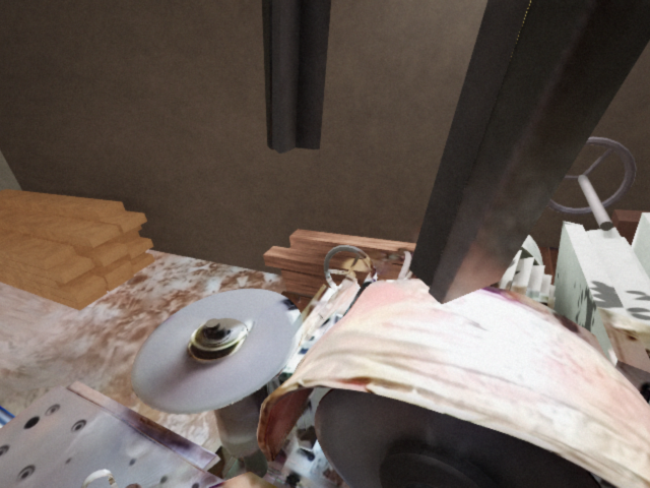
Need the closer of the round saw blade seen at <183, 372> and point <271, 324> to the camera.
The closer one is the round saw blade seen at <183, 372>.
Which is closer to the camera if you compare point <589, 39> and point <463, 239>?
Point <589, 39> sits closer.
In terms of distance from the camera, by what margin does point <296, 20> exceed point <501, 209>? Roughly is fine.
Just about 6 cm.
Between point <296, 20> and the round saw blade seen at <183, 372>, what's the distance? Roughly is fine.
Around 48 cm, point to point.
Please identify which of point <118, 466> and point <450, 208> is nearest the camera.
That's point <450, 208>.
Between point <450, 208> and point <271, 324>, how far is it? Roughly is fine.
Around 52 cm.
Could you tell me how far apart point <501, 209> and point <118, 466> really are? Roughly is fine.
~52 cm
